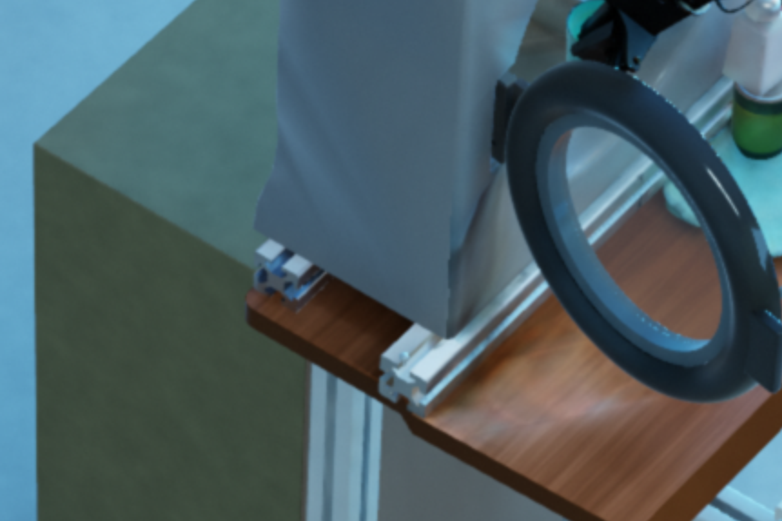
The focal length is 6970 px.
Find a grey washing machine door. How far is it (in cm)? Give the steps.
Pixel: (632, 164)
Opposite edges: (557, 63), (726, 400)
Apparent span = sqrt((726 - 557)**2 + (400 - 63)**2) = 377 px
Actual span ~ 24.8 cm
Depth = focal length * actual span / apparent span = 6970 * 24.8 / 377 = 458.5 cm
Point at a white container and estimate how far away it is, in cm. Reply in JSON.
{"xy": [772, 48], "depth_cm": 486.9}
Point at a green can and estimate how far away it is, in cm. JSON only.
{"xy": [764, 120], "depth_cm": 490.2}
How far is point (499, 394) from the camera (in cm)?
478.4
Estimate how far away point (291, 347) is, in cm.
482.2
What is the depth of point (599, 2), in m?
4.762
